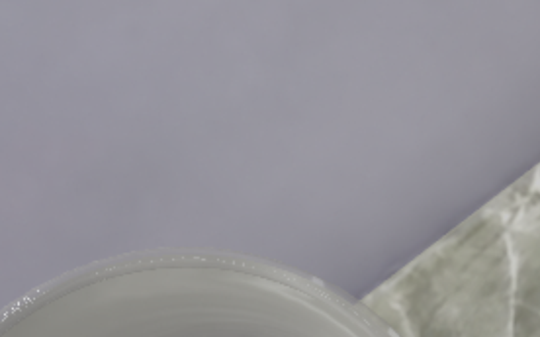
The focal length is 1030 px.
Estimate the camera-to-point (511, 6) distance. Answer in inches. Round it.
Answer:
Approx. 20 inches
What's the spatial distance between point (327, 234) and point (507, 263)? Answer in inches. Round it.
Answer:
Approx. 4 inches
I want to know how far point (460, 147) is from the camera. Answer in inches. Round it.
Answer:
Approx. 21 inches
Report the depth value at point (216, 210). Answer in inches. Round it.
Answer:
Approx. 19 inches
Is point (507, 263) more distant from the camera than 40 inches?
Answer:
No
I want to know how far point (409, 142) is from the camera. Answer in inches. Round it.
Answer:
Approx. 20 inches
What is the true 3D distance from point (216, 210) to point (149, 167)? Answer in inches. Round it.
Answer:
Approx. 2 inches
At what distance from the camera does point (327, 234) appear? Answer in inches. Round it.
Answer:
Approx. 21 inches
